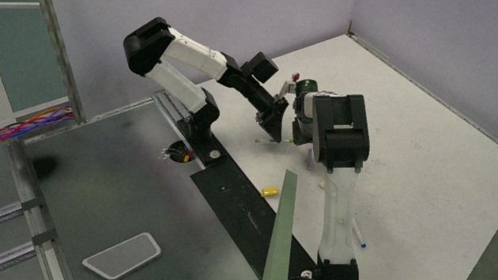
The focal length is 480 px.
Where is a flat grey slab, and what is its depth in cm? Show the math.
Position in the image: (106, 260)
Edge pixels: (94, 272), (157, 244)
Size in the image = sqrt((157 - 94)^2 + (272 - 244)^2) = 69 px
Physical size ≈ 15.7 cm
Distance = focal length * physical size / size in the image = 480 * 15.7 / 69 = 109.2 cm
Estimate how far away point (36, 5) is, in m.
1.332
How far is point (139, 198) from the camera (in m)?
1.275
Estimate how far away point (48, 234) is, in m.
1.192
